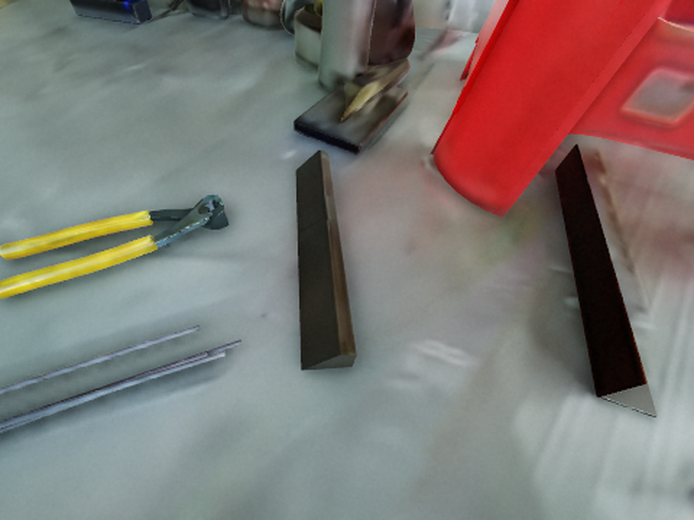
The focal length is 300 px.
the long brown block near (317, 230) distance to camera - 25.5 cm
the grey cylinder near (354, 16) rearward offset from point (64, 340) - 18.9 cm
the yellow handled pliers near (207, 208) vs the flat black block near (343, 127) closest - The yellow handled pliers
point (550, 25) observed depth - 23.3 cm
which nearer point (380, 59) or point (220, 260) - Point (220, 260)
camera range to point (570, 312) - 25.6 cm
